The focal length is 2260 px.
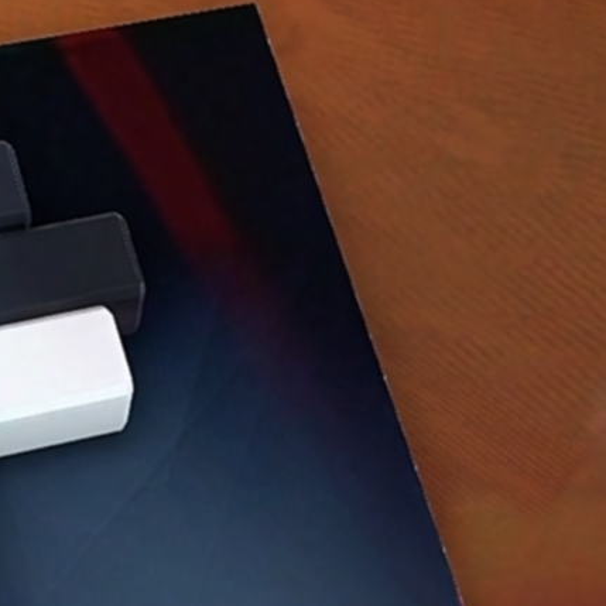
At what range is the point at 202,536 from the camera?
455mm

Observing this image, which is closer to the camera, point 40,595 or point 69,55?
point 40,595

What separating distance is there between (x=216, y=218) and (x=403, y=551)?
8.5 centimetres

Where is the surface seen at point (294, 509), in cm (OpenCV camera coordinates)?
(-0.2, 4.2, 46.1)

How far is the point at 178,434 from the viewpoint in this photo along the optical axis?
465mm

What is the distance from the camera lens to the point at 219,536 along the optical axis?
17.93 inches

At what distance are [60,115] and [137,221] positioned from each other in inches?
1.24

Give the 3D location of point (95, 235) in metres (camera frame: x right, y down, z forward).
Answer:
(-0.042, -0.014, 0.461)

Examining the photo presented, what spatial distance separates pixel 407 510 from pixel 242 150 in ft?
0.298

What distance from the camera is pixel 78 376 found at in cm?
44.5

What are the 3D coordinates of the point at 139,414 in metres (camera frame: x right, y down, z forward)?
(-0.034, 0.023, 0.465)

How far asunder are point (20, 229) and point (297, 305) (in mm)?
62

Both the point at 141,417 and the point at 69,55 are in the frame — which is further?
the point at 69,55

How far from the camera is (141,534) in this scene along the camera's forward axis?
0.453 meters

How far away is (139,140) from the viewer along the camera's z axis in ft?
1.631

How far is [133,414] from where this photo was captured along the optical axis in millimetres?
465

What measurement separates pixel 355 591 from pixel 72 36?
144 mm

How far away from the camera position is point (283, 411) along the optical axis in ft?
1.544

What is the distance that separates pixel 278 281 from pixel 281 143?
0.035 m

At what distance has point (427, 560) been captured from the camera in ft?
1.508
